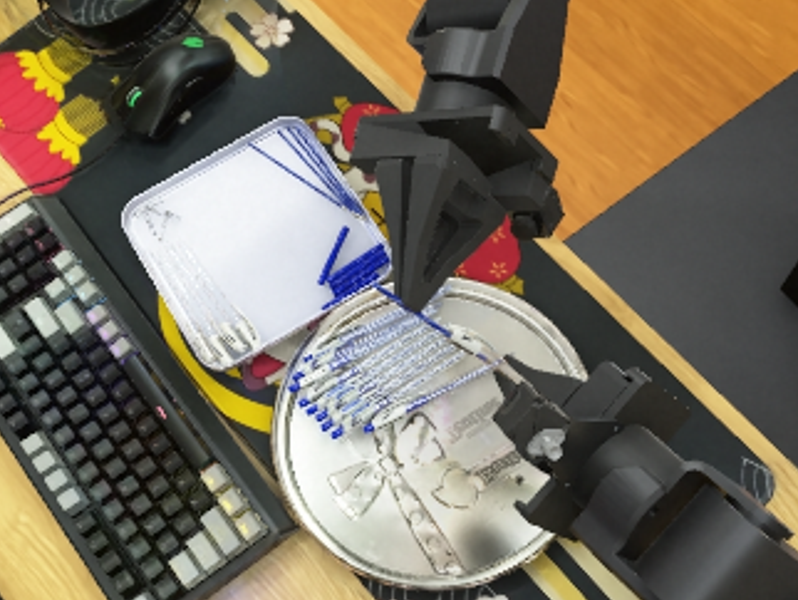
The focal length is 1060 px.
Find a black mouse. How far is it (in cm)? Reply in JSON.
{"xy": [152, 83], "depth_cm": 92.9}
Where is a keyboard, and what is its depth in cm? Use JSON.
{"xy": [23, 303], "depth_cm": 88.7}
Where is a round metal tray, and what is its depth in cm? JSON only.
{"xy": [439, 477], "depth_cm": 83.2}
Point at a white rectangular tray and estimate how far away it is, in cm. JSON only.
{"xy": [239, 214], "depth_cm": 91.8}
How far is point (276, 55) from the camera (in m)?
0.97
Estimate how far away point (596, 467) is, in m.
0.57
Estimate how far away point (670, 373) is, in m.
0.84
